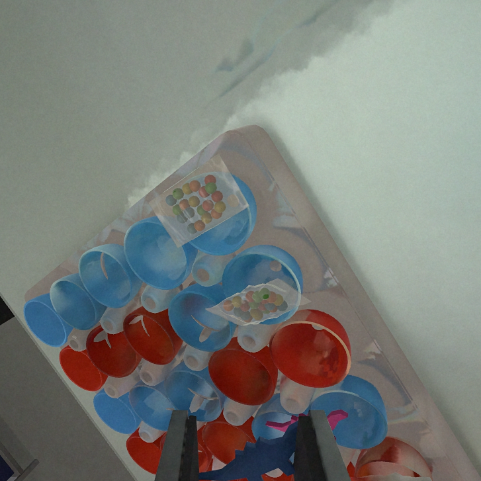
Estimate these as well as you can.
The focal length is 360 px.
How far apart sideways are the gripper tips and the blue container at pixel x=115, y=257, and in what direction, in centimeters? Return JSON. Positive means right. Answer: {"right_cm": -5.3}
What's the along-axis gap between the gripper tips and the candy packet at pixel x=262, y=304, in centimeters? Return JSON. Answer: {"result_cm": 2.8}
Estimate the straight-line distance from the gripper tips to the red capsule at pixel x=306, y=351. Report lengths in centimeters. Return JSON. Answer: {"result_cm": 5.6}
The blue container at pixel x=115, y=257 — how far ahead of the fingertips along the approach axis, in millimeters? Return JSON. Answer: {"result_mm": 67}
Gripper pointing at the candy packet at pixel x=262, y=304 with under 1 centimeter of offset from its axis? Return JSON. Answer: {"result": false}
